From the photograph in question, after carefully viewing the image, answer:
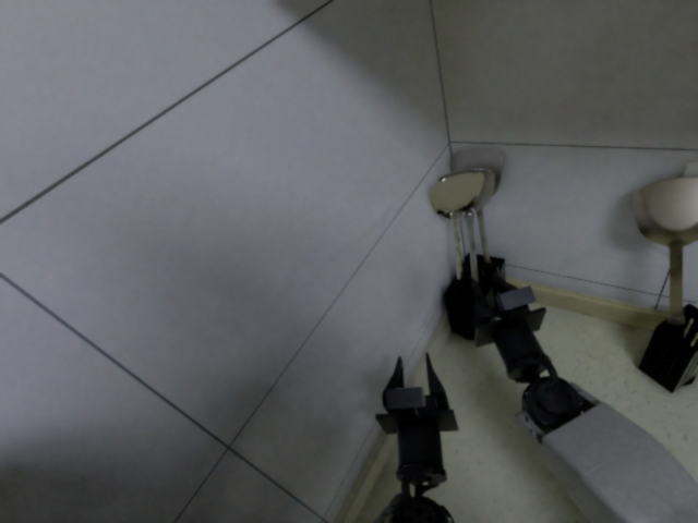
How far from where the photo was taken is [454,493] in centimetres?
67.4

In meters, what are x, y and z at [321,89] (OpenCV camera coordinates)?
(-0.030, -0.186, 0.425)

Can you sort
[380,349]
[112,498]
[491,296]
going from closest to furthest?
[112,498] < [380,349] < [491,296]

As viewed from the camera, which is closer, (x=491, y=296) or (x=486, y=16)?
(x=486, y=16)

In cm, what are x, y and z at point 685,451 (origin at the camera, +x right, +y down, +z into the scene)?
(53.1, 30.1, 62.1)

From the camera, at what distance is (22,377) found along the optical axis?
0.256 meters

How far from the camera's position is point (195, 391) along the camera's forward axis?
1.218ft

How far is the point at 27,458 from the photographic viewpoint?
0.268m

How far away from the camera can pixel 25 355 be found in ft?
0.837

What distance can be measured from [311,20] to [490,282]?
0.611m

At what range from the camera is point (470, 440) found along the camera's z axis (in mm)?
724

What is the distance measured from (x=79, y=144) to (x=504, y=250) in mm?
779

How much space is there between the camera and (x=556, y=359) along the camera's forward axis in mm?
783

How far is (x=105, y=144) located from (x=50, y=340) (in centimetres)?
13.8

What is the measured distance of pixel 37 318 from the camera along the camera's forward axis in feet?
0.841

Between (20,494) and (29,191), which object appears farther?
(20,494)

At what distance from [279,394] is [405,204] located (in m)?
0.346
